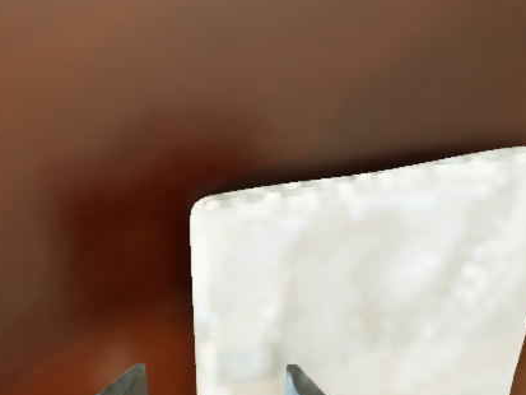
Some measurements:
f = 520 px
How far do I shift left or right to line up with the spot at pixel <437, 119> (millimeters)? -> 64 mm to the right.
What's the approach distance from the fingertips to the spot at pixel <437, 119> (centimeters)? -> Roughly 3.4 cm.
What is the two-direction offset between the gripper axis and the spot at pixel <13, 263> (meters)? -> 0.058 m to the left, 0.032 m up.
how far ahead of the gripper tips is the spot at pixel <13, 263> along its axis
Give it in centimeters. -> Roughly 1.3 cm.
